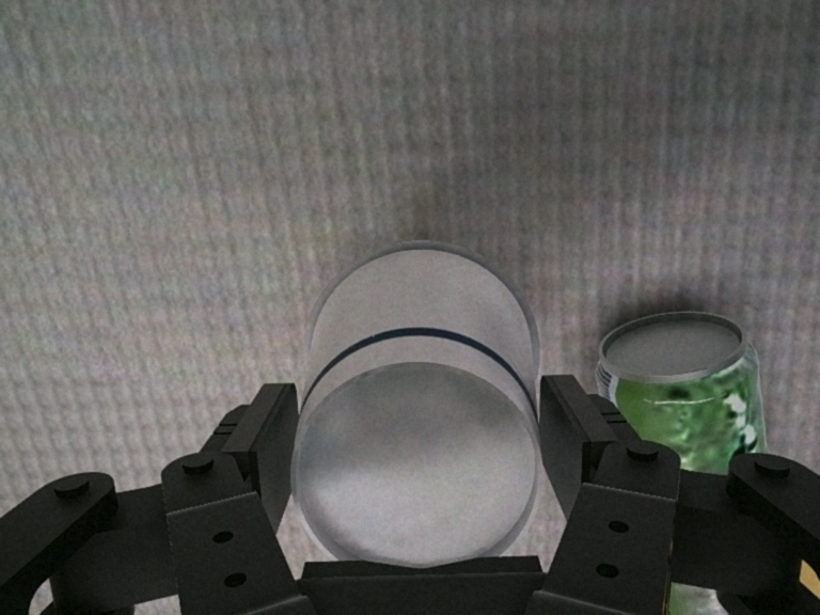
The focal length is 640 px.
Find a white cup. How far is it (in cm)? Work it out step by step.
Pixel: (464, 364)
Endpoints: (301, 404), (537, 404)
Span in pixels = 537 - 301 = 236 px
True span ≈ 4.9 cm
Depth = focal length · true span / span in pixels = 640 · 4.9 / 236 = 13.3 cm
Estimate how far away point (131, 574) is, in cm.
10.2
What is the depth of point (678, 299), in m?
0.266
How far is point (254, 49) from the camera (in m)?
0.234
